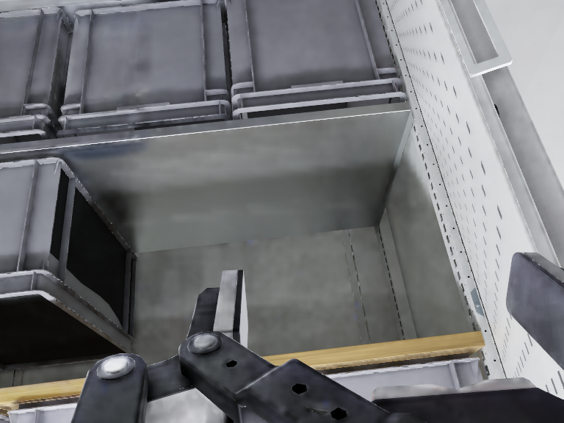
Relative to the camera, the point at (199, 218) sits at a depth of 140 centimeters.
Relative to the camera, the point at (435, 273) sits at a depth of 114 centimeters.
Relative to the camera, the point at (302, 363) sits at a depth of 9 centimeters.
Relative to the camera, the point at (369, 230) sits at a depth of 160 centimeters.
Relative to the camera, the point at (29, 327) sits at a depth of 113 centimeters.
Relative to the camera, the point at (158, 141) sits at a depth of 107 centimeters.
